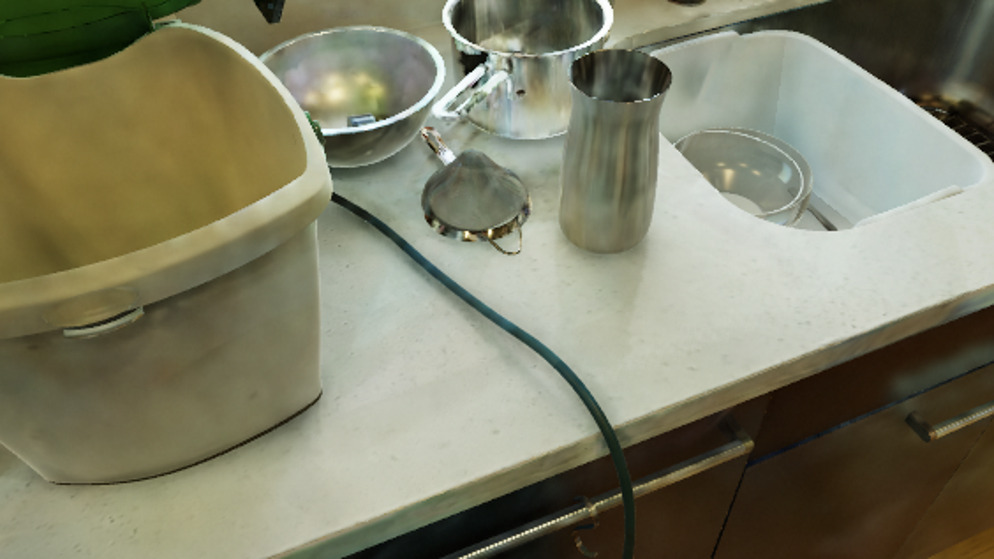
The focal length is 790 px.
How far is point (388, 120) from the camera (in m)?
0.72
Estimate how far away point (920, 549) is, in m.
1.27
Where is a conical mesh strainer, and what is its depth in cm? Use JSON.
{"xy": [457, 207], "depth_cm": 70.8}
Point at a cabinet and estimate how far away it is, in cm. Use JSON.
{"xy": [876, 455], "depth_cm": 89.4}
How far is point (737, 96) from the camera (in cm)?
108.6
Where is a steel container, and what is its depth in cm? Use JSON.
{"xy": [501, 7], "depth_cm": 88.2}
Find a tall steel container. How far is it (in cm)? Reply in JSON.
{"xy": [628, 127], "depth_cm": 61.1}
